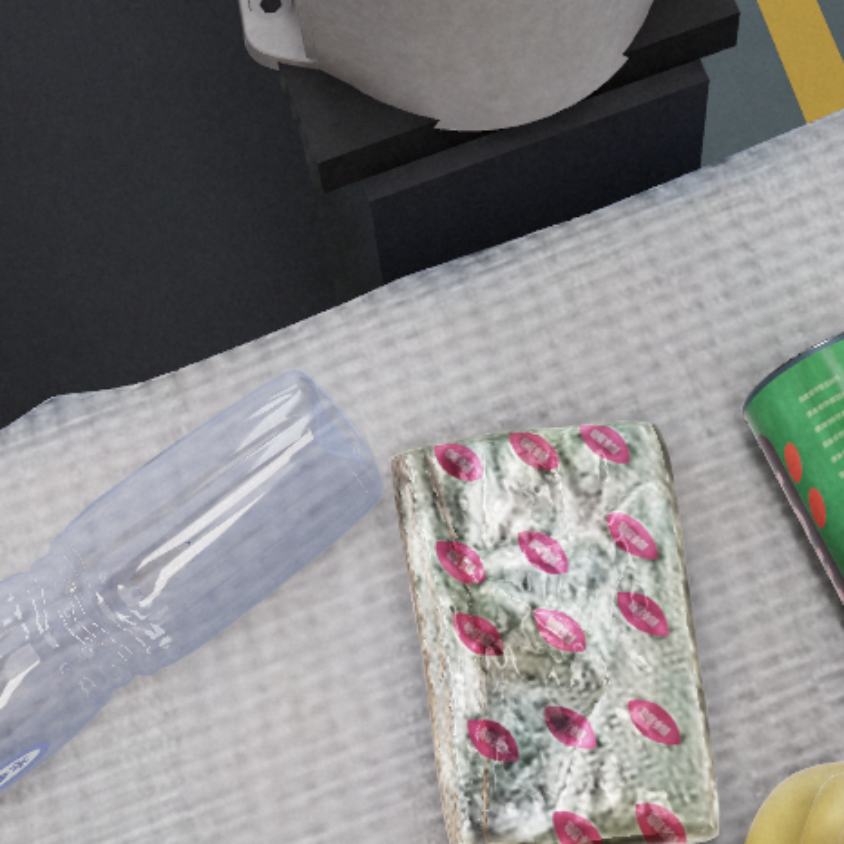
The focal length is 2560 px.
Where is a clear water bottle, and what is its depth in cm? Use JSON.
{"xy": [299, 497], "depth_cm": 87.9}
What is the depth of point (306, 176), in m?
1.621
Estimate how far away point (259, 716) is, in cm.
90.9
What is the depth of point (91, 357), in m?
1.589
